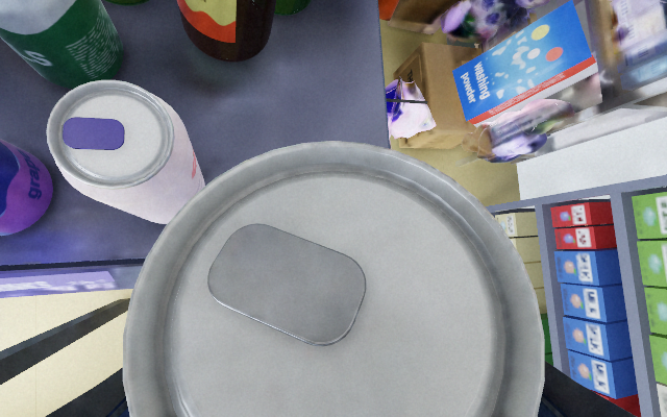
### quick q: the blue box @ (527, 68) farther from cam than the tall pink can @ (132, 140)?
yep

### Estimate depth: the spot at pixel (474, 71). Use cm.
149 centimeters

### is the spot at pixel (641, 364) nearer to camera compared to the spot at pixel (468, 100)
yep

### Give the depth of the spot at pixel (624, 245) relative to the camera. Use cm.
112 centimeters

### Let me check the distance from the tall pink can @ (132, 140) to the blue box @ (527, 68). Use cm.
154 centimeters

